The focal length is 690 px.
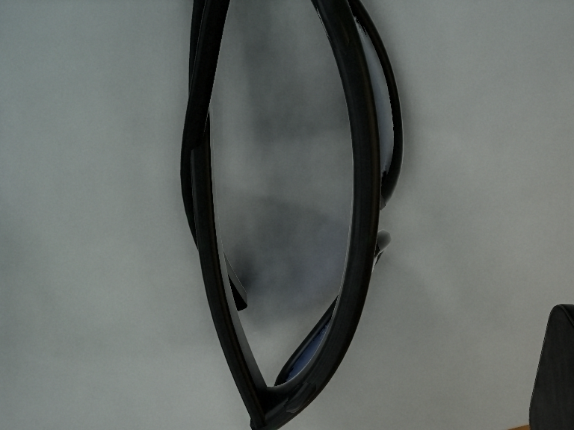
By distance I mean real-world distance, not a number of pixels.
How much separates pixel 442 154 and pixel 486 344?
0.228ft

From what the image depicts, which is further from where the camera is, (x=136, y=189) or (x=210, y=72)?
(x=136, y=189)

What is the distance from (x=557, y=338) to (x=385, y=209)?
0.121m

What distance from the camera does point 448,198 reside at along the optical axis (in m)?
0.201

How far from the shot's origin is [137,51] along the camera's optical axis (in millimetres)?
182

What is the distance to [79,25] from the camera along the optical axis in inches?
7.03

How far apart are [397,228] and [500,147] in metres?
0.037

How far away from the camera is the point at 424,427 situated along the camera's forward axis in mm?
240

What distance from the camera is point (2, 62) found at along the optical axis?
0.182 meters

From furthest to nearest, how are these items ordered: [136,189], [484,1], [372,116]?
[136,189]
[484,1]
[372,116]

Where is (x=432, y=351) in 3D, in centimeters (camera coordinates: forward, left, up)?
(22.5, -4.8, -4.5)

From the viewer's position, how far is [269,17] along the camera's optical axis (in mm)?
178

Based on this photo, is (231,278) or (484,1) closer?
(484,1)

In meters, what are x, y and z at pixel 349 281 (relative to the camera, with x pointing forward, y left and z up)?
(0.168, -0.015, -0.016)

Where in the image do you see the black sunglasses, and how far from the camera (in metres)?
(376, 68), 0.166 metres

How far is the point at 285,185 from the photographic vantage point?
19.9cm

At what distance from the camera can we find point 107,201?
0.200 m
